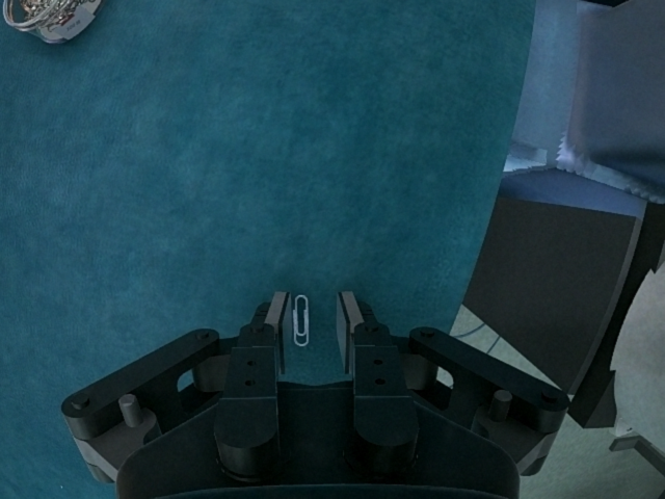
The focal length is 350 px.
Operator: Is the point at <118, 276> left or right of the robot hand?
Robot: Left
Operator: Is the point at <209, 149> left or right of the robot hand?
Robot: Left
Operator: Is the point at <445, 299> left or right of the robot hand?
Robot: Right
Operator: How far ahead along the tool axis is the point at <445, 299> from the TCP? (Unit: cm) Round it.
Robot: 2 centimeters
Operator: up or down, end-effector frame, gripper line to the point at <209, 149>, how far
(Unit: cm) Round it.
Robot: Up 8 centimeters
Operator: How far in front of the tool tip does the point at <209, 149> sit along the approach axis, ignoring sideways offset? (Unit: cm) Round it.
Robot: 2 centimeters
